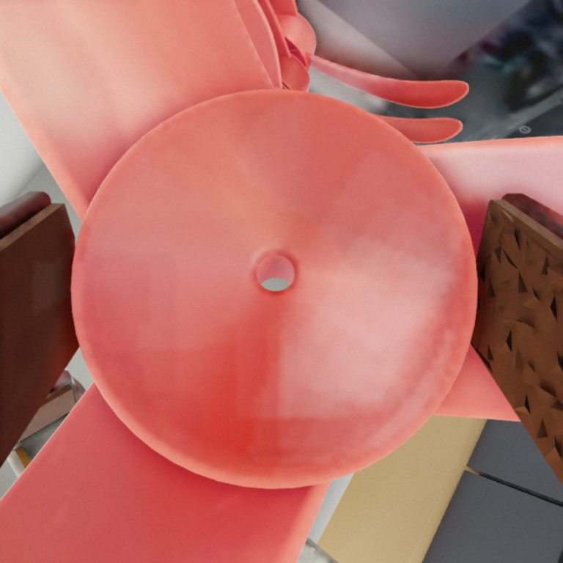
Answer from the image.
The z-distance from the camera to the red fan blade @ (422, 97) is 19 inches.
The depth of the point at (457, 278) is 3 inches.
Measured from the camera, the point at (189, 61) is 4 inches away.
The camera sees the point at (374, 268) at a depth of 3 inches.
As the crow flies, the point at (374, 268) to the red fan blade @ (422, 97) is 18 inches.
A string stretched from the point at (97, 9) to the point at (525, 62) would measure 16 inches.
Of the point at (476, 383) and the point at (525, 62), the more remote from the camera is the point at (525, 62).
